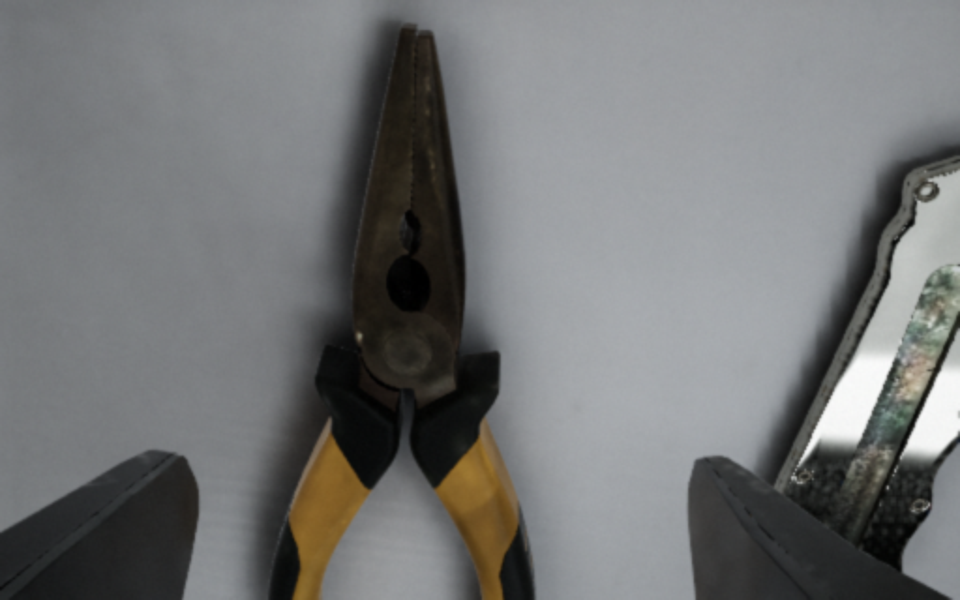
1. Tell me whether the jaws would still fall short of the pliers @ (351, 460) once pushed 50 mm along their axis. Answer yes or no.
no
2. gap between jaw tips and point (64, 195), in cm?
10.2 cm
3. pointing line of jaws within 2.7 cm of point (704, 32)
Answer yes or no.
no
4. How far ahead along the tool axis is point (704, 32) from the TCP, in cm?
7.9 cm
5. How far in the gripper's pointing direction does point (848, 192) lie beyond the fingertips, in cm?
6.9 cm
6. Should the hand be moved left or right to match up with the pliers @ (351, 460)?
left
